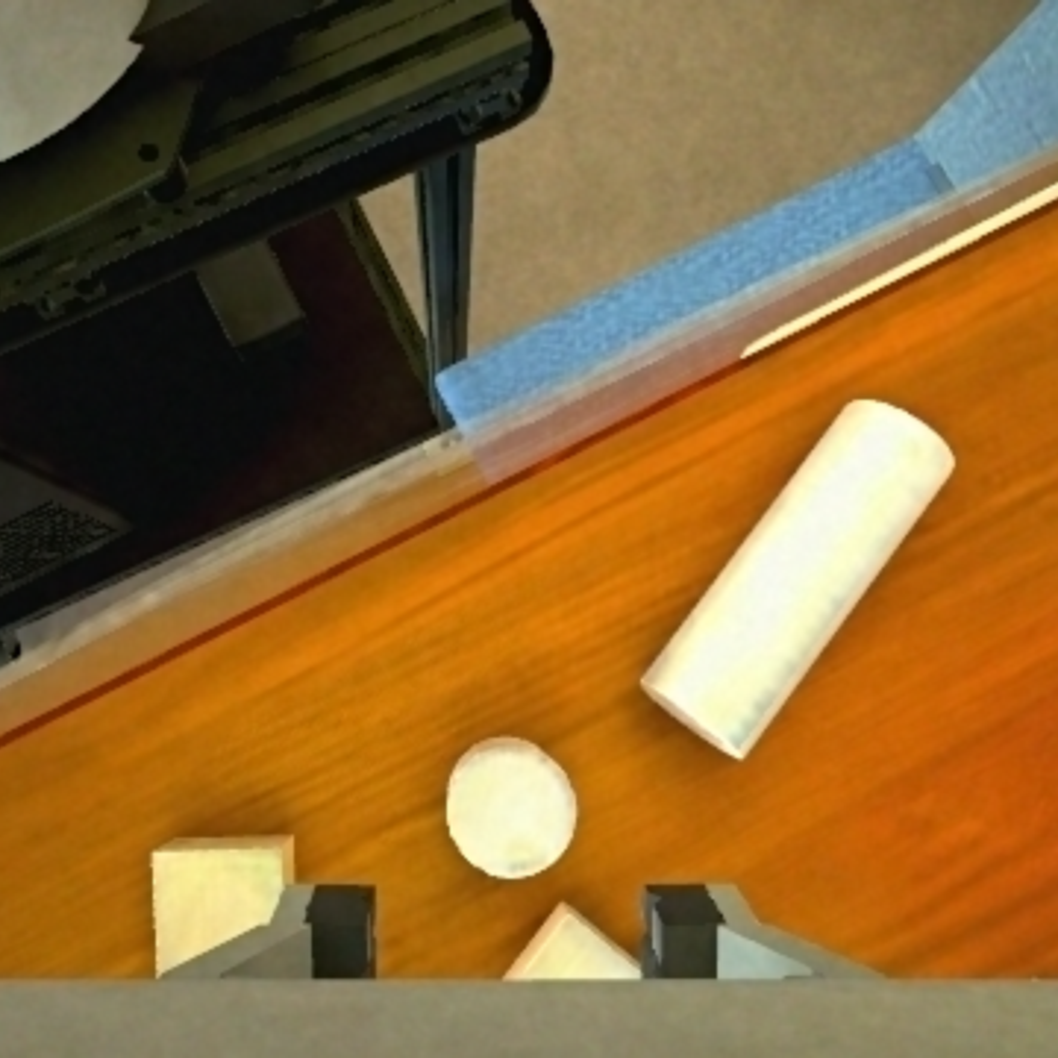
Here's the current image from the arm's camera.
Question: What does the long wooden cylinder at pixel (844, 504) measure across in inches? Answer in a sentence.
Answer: I'd say 1.2 inches.

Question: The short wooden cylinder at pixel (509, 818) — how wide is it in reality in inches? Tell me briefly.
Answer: About 1.1 inches.

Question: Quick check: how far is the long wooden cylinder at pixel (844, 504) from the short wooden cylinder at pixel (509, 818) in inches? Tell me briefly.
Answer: Roughly 4.2 inches.

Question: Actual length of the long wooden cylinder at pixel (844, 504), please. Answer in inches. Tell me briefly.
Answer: 3.6 inches end to end.

